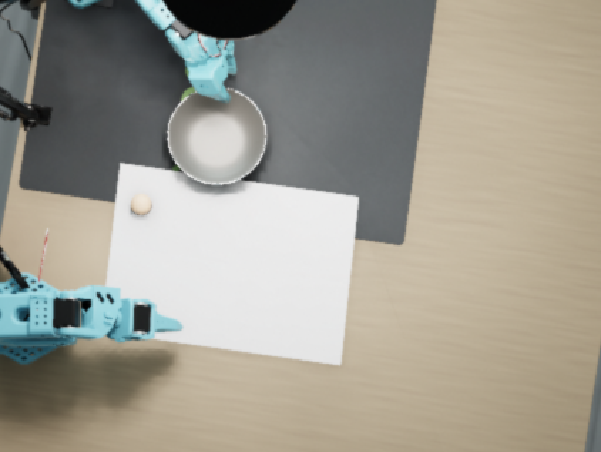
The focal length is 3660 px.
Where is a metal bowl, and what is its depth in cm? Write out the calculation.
Pixel: (198, 150)
Edges: (168, 143), (266, 129)
Span in pixels = sqrt((266 - 168)^2 + (143 - 129)^2) = 99 px
Actual span: about 12.1 cm
Distance = focal length * actual span / span in pixels = 3660 * 12.1 / 99 = 447.3 cm
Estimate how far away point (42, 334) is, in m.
4.313
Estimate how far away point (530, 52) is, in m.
4.554
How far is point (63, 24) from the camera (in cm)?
453.2
